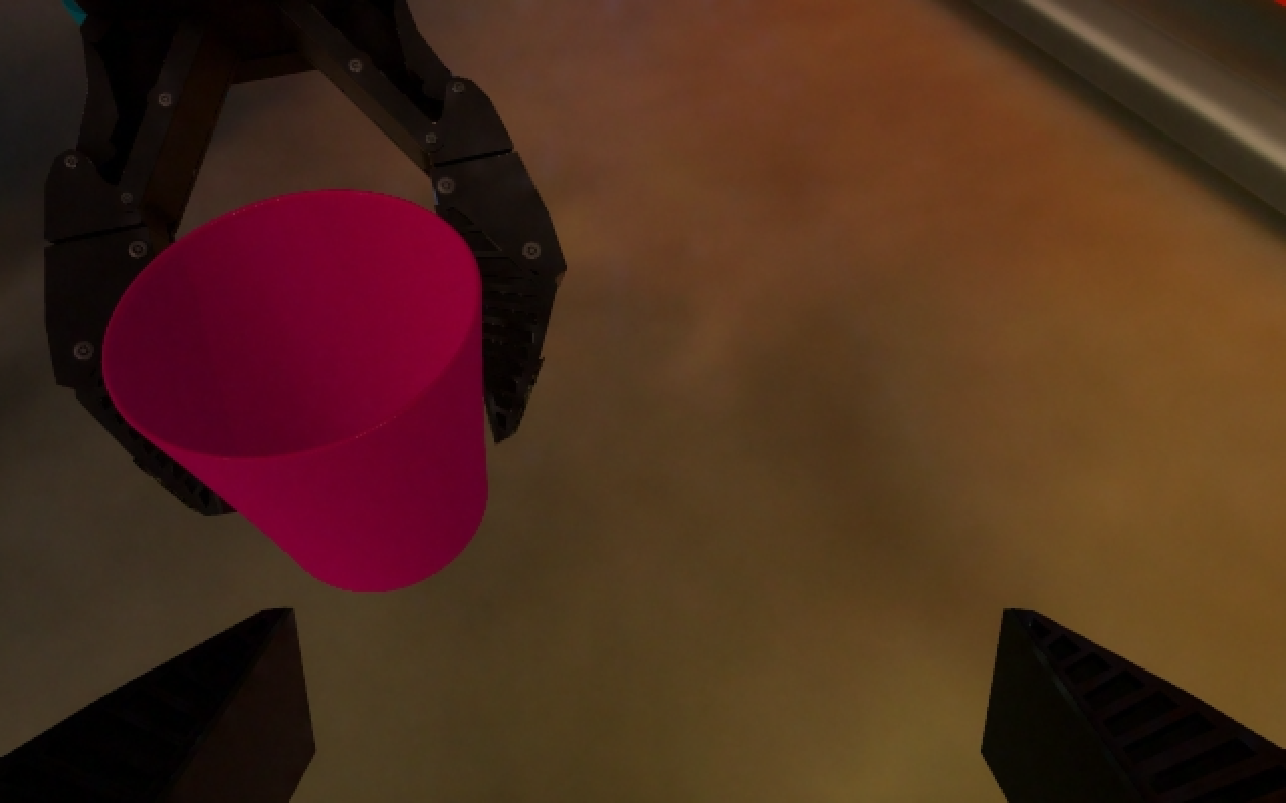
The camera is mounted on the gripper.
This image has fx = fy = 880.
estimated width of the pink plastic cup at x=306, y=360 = 10 cm
